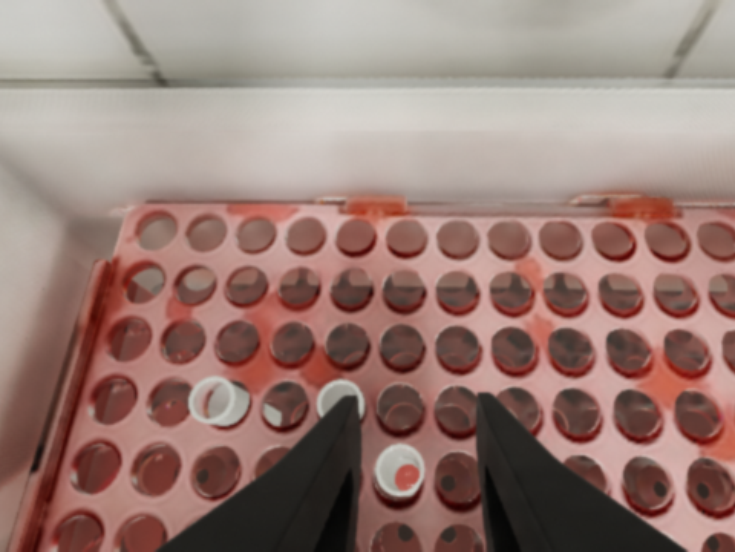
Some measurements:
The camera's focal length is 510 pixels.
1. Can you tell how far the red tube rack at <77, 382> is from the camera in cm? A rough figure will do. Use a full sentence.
Looking through the camera, the red tube rack at <77, 382> is about 15 centimeters away.
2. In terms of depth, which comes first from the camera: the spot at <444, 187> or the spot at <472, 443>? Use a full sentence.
Out of the spot at <444, 187> and the spot at <472, 443>, closest to the camera is the spot at <472, 443>.
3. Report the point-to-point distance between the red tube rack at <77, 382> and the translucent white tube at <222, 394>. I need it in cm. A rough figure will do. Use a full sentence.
As the crow flies, the red tube rack at <77, 382> to the translucent white tube at <222, 394> is 4 centimeters.
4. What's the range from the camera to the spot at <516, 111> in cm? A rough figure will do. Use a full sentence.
The spot at <516, 111> appears at a camera distance of 14 centimeters.
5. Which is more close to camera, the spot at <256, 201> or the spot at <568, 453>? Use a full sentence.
Of the spot at <256, 201> and the spot at <568, 453>, nearest the camera position is the spot at <568, 453>.
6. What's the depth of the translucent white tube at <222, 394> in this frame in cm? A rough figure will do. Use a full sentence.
Measured from the camera, the translucent white tube at <222, 394> is 15 centimeters away.
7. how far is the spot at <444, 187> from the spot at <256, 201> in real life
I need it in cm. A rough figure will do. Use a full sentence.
The 3D distance between the spot at <256, 201> and the spot at <444, 187> comes to 6 centimeters.
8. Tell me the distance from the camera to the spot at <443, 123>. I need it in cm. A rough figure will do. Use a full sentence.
In this image, the depth of the spot at <443, 123> is roughly 14 centimeters.
